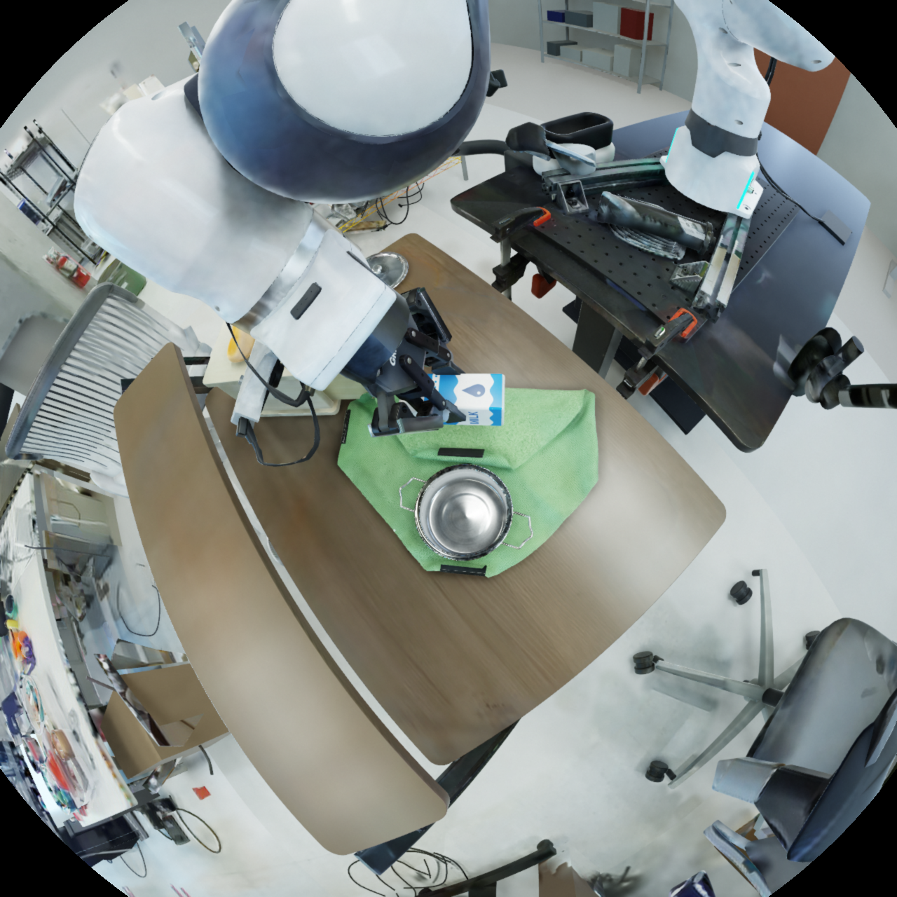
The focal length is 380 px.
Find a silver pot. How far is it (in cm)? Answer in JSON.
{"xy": [448, 520], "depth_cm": 40.3}
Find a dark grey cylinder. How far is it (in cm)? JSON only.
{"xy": [695, 233], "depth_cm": 39.4}
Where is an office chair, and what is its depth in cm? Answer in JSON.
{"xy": [827, 644], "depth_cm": 39.9}
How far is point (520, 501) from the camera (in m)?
0.402
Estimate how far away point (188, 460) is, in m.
0.343
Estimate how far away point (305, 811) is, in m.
0.215
